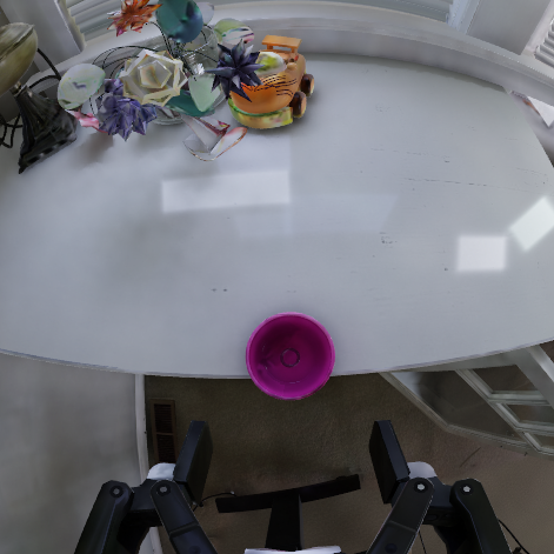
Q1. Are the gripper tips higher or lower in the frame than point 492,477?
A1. higher

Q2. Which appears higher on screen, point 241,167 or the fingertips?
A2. point 241,167

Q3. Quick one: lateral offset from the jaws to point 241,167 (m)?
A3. 0.048 metres to the left

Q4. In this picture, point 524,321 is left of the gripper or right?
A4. right

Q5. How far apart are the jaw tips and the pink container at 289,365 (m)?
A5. 0.072 metres

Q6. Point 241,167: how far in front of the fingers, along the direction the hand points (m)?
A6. 0.183 metres

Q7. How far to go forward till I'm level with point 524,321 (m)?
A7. 0.091 metres

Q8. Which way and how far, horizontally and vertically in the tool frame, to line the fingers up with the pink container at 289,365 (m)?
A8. 0.001 metres to the left, then 0.011 metres down

